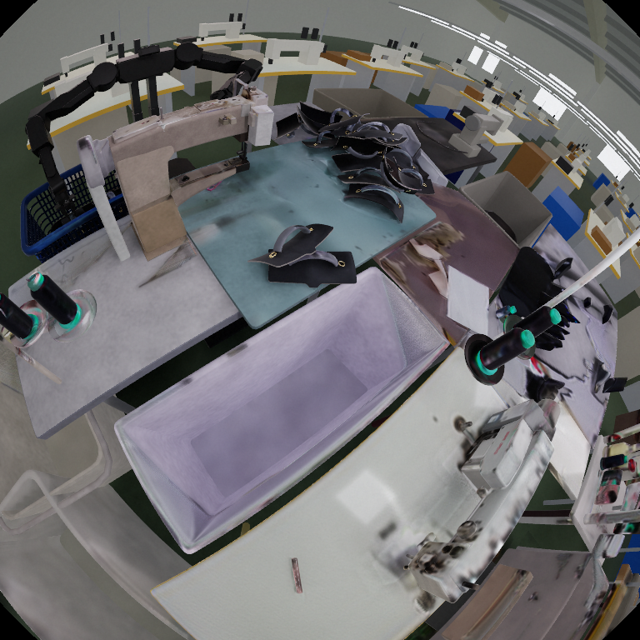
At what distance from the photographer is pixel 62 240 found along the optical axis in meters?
0.78

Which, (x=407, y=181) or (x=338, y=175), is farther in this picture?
(x=407, y=181)

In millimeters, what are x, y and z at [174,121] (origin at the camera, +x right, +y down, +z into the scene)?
(-350, -478, 534)

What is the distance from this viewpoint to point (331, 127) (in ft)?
3.90

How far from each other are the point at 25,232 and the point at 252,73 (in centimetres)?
123.5

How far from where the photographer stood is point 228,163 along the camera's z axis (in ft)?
2.66

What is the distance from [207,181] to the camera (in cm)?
77.7

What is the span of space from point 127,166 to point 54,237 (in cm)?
53.4

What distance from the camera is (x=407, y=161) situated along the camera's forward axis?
1292 millimetres

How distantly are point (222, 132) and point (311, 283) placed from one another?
501mm

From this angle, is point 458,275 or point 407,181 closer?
point 458,275

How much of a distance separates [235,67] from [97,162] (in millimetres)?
1120

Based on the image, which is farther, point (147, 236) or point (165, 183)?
point (147, 236)

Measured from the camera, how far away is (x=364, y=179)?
106.7 cm

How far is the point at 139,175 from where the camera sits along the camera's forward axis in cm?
58.7

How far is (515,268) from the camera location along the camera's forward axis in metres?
1.10

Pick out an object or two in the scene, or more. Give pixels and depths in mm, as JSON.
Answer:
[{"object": "thread stand", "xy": [88, 302], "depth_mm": 444}, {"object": "black curved panel", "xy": [411, 191], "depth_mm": 1081}, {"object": "white paper sheet", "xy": [473, 307], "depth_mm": 946}, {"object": "blue crate", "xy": [31, 241], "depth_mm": 741}, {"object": "thread cone", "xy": [64, 304], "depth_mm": 374}, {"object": "white sewing machine", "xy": [162, 200], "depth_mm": 690}]

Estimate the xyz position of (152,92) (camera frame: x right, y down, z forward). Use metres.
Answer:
(-0.848, -1.147, 0.999)
